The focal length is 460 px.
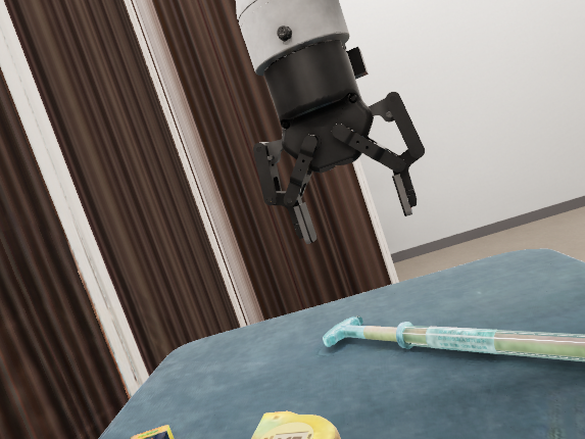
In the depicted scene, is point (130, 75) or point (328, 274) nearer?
point (130, 75)

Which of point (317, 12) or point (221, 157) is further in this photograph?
point (221, 157)

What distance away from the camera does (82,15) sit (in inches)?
44.90

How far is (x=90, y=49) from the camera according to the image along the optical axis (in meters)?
1.125

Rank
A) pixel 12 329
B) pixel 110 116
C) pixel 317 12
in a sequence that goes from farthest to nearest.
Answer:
pixel 110 116
pixel 12 329
pixel 317 12

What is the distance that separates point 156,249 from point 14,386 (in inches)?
17.88

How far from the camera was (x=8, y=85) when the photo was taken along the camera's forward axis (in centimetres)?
84.2

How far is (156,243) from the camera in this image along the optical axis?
1.153 m

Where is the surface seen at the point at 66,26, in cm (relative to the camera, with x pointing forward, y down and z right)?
(105.7, -46.2, -53.8)

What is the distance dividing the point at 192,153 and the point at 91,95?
438 mm

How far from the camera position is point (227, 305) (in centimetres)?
146.9

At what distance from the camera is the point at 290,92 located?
1.252 feet

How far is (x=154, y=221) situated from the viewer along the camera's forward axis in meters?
1.179

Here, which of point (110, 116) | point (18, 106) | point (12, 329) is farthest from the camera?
point (110, 116)

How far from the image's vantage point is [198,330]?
1.232 meters

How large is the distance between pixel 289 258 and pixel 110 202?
26.32 inches

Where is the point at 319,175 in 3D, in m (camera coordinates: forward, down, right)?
(1.500, -0.145, 0.085)

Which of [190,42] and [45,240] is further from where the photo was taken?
[190,42]

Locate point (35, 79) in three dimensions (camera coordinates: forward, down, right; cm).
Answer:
(88.8, -28.3, -51.9)

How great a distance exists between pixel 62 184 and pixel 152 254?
306mm

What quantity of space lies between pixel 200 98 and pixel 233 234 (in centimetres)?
45.3

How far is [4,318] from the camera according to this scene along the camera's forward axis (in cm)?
78.4

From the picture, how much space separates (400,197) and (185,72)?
4.010ft
